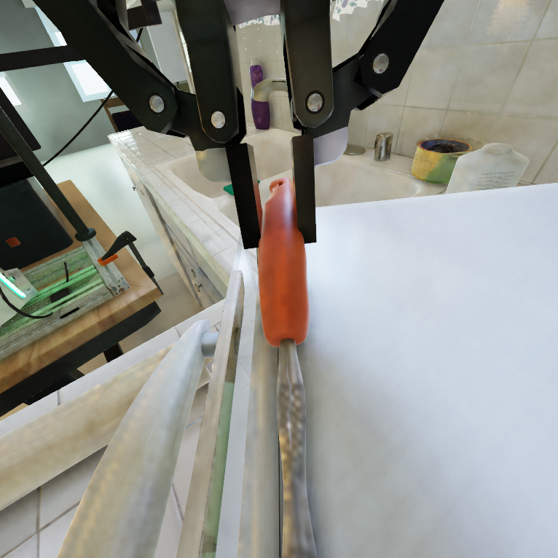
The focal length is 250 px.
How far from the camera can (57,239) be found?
70.3cm

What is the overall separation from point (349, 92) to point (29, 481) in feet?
1.168

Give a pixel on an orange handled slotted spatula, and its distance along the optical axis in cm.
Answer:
[285,250], 8.5 cm

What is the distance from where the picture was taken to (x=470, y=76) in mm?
555

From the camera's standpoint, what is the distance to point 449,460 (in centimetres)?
6.4

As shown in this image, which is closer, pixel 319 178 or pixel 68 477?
pixel 68 477

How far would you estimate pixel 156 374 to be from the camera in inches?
3.61

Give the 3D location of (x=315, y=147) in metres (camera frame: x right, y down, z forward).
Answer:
(0.011, -0.044, 0.086)

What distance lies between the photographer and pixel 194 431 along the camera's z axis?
25.5cm

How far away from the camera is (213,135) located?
0.258 feet

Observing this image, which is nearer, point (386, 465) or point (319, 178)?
point (386, 465)

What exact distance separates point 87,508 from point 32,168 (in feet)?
2.575

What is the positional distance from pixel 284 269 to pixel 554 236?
0.431 ft

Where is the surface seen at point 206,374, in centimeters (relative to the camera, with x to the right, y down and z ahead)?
(-8.2, 10.3, 26.5)

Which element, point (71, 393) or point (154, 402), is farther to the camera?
point (71, 393)

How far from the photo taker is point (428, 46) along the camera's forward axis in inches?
23.10

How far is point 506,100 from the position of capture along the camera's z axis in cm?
53.1
